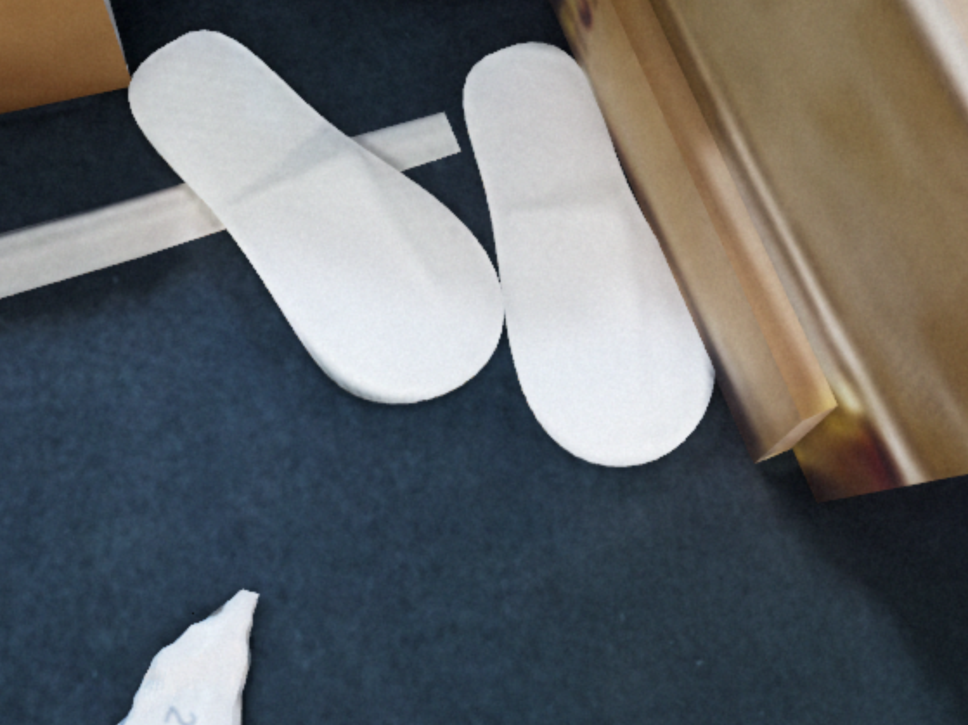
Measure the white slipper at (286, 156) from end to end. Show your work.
Actual span ≈ 27.7 cm
Edges: (193, 31), (459, 385)
Span in pixels = √((459 - 193)² + (385 - 31)²) = 443 px
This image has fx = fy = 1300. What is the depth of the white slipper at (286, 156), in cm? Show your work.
Depth = focal length × actual span / span in pixels = 1300 × 27.7 / 443 = 81.3 cm
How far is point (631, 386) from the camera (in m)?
0.758
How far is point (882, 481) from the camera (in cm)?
67.0
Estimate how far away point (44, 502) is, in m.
0.689
